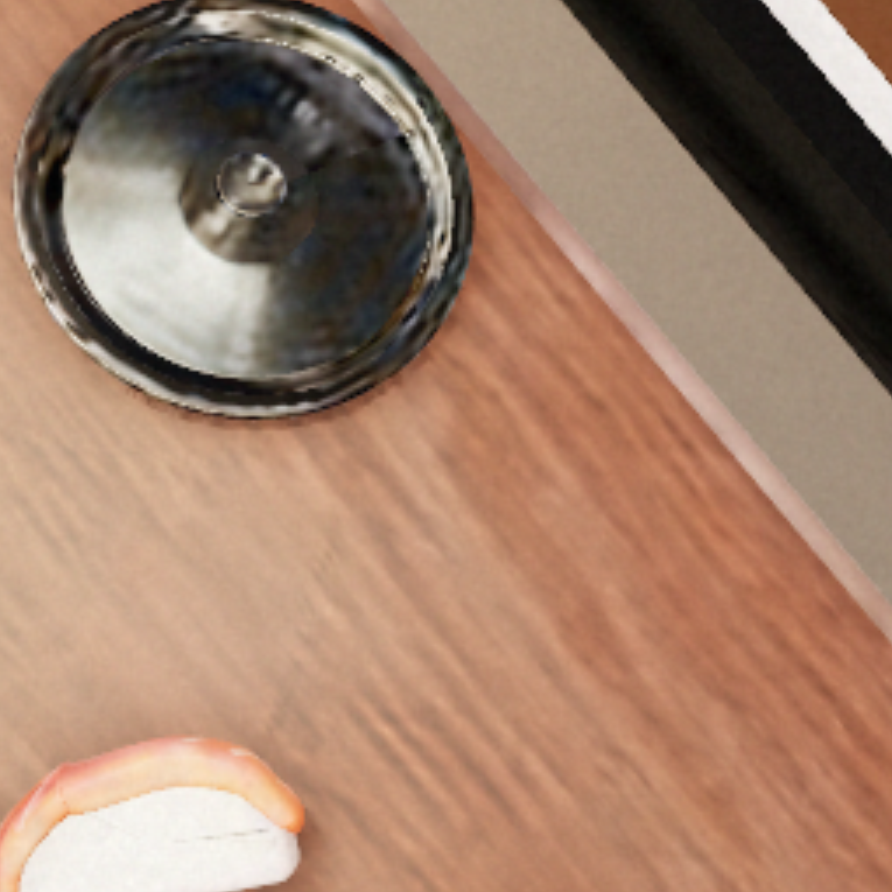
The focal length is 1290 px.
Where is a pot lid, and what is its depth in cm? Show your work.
Pixel: (187, 169)
Opposite edges: (35, 101), (451, 309)
Span in pixels = √((451 − 35)² + (309 − 101)²) = 465 px
Physical span ≈ 9.8 cm
Distance = focal length × physical span ÷ span in pixels = 1290 × 9.8 ÷ 465 = 27.2 cm
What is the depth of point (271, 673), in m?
0.27
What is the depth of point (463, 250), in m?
0.29
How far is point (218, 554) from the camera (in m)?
0.27
